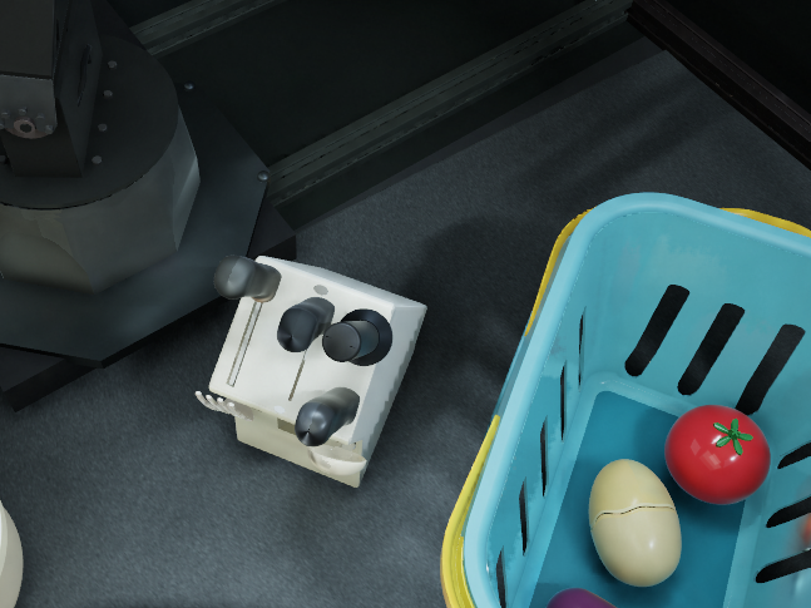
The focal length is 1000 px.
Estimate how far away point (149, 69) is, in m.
0.547
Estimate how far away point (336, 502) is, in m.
0.532
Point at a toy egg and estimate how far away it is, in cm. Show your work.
Pixel: (628, 492)
Edge pixels: (590, 497), (663, 482)
Size in pixels = sqrt((663 - 590)^2 + (497 - 482)^2) = 75 px
Real size ≈ 3.6 cm
Distance from the camera = focal length * real size / size in pixels = 1000 * 3.6 / 75 = 48.0 cm
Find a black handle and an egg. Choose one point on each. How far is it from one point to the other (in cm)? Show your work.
Black handle: pixel (367, 341), depth ≈ 40.0 cm
Egg: pixel (622, 543), depth ≈ 48.4 cm
Offset in the image plane ≈ 16.3 cm
Depth offset = 48.4 - 40.0 = 8.4 cm
Straight-line distance = sqrt(offset in the image plane^2 + depth offset^2) = sqrt(16.3^2 + 8.4^2) = 18.3 cm
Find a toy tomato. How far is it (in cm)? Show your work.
Pixel: (720, 440)
Edge pixels: (682, 488), (751, 419)
Size in pixels = sqrt((751 - 682)^2 + (488 - 419)^2) = 98 px
Real size ≈ 5.0 cm
Distance from the camera = focal length * real size / size in pixels = 1000 * 5.0 / 98 = 51.0 cm
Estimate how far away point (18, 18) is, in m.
0.430
